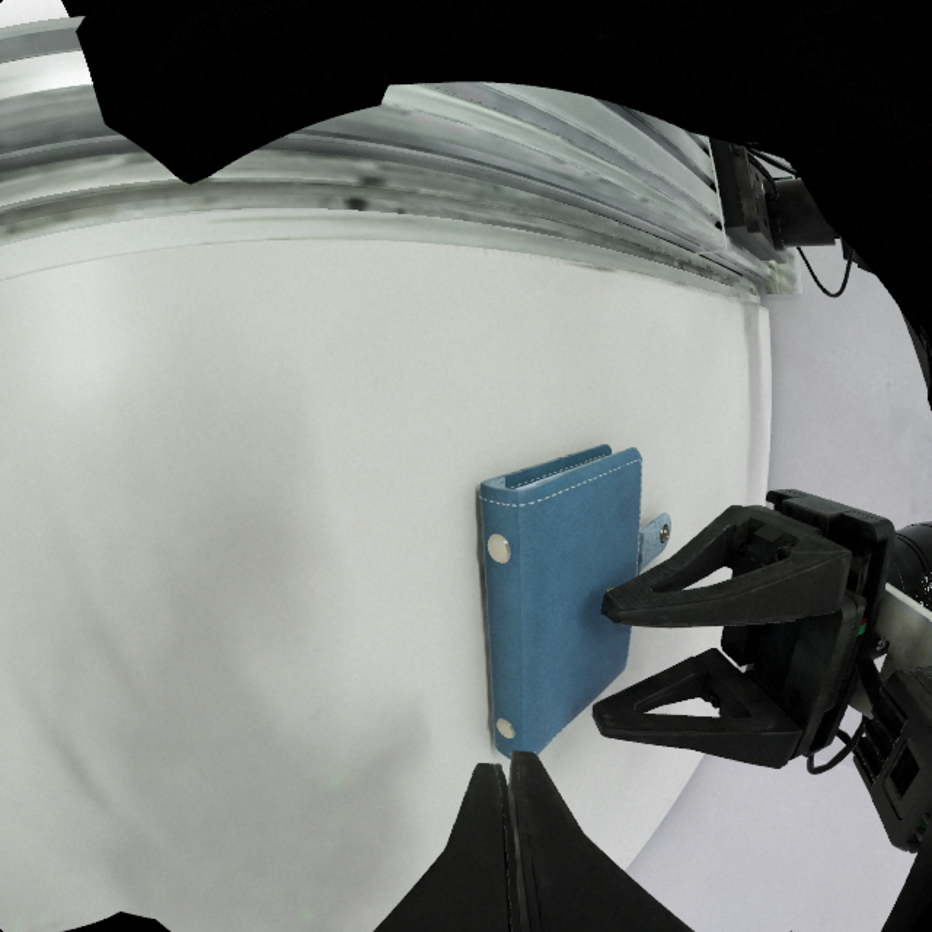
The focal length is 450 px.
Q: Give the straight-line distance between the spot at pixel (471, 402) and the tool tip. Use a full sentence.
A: The straight-line distance between the gripper tips and the spot at pixel (471, 402) is 9.6 cm.
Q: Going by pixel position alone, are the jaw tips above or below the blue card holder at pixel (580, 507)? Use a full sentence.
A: The jaw tips appear below the blue card holder at pixel (580, 507) in the picture.
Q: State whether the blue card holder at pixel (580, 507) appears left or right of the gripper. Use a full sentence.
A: Measured against the claw, the blue card holder lies right.
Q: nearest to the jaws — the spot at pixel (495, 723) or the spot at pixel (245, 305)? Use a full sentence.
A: Weighing the spot at pixel (495, 723) against the spot at pixel (245, 305), the one closer to the hand is the spot at pixel (495, 723).
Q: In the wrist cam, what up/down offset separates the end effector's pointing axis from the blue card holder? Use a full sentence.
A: In the tool frame, the up-or-down offset from the tool line to the blue card holder is 4.7 cm up.
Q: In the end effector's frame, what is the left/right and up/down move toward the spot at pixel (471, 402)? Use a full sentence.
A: The in-plane displacement from the gripper axis to the spot at pixel (471, 402) amounts to 0.4 cm left and 7.9 cm up.
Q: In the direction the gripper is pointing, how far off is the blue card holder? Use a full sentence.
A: Depth-wise, along the approach, the blue card holder lies in front of the fingers by 6.1 cm.
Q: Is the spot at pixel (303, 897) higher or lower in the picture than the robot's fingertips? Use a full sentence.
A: In the picture, the spot at pixel (303, 897) appears lower than the robot's fingertips.
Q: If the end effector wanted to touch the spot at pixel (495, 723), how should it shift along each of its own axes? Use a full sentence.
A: The TCP reaches the spot at pixel (495, 723) after a tool-frame translation of 0.5 cm right, 3.2 cm down and 5.8 cm forward.
